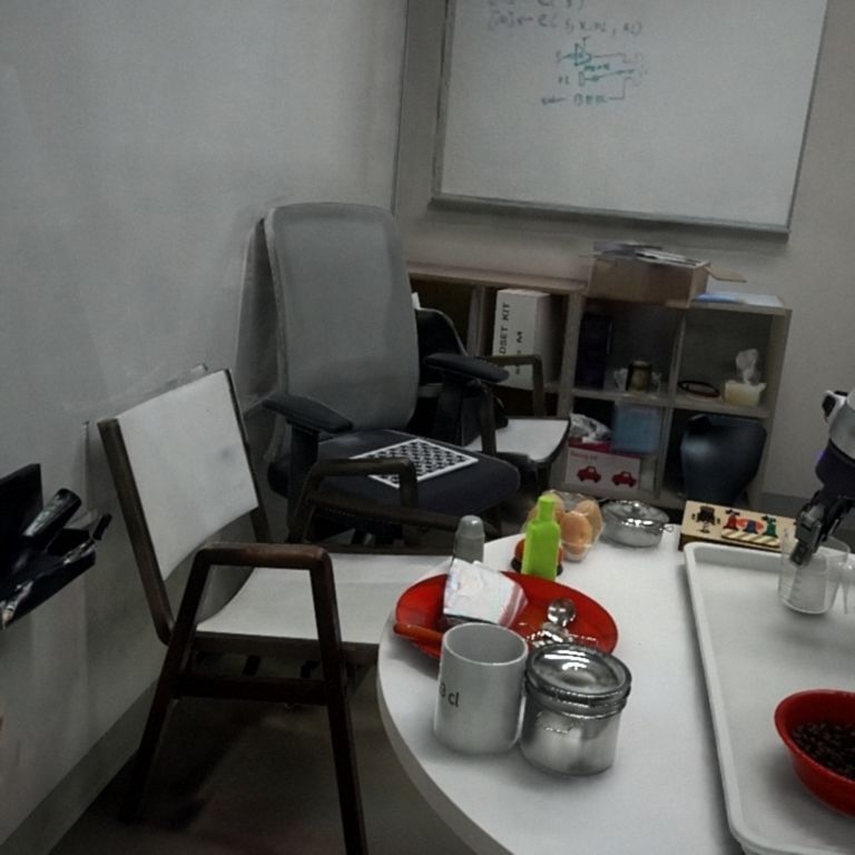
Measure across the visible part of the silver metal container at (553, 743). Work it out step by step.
Real span ≈ 8.9 cm
Endpoints: (522, 724), (617, 741)
Span in pixels = √((617 − 522)² + (741 − 724)²) = 97 px
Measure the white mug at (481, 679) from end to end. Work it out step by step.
Real span ≈ 12.5 cm
Endpoints: (474, 755), (487, 623)
Span in pixels = √((487 − 474)² + (755 − 623)²) = 133 px
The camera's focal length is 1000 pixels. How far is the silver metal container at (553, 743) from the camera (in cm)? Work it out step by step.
Distance = focal length × real span / span in pixels = 1000 × 8.9 / 97 = 91.8 cm
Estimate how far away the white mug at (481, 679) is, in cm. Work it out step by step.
Distance = focal length × real span / span in pixels = 1000 × 12.5 / 133 = 94.0 cm
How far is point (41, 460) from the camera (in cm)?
159.3
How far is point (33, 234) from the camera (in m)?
1.490
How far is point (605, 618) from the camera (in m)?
1.176
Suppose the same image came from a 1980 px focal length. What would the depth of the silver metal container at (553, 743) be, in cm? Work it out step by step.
Distance = focal length × real span / span in pixels = 1980 × 8.9 / 97 = 181.7 cm
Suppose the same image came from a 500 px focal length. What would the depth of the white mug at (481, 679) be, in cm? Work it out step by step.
Distance = focal length × real span / span in pixels = 500 × 12.5 / 133 = 47.0 cm
